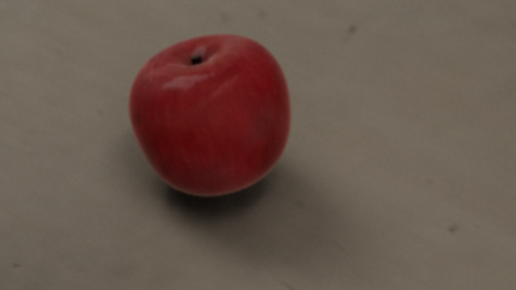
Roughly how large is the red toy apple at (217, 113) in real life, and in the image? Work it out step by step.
True size ≈ 7.6 cm
Opposite edges: (134, 134), (290, 95)
Apparent size = √((290 - 134)² + (134 - 95)²) = 161 px
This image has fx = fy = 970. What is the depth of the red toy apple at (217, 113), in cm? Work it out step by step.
Distance from the camera = focal length × true size / apparent size = 970 × 7.6 / 161 = 45.8 cm
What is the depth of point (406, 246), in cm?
48.8
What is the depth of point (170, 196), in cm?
49.2
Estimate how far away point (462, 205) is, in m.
0.516
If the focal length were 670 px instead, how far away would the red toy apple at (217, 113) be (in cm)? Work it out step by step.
Distance from the camera = focal length × true size / apparent size = 670 × 7.6 / 161 = 31.6 cm
